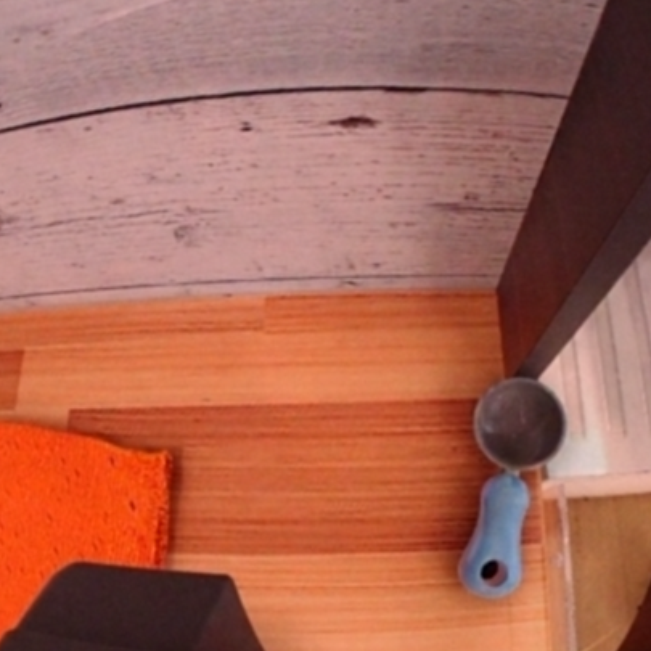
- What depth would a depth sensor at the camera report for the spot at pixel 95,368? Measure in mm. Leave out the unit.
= 248
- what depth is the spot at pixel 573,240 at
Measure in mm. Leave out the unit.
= 141
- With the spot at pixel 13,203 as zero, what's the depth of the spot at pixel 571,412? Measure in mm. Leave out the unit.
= 36
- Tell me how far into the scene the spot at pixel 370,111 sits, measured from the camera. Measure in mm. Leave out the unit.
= 149
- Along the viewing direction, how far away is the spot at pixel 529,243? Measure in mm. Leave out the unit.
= 186
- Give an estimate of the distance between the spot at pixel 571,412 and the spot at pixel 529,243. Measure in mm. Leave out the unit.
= 78
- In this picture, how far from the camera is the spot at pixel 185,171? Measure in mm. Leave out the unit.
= 174
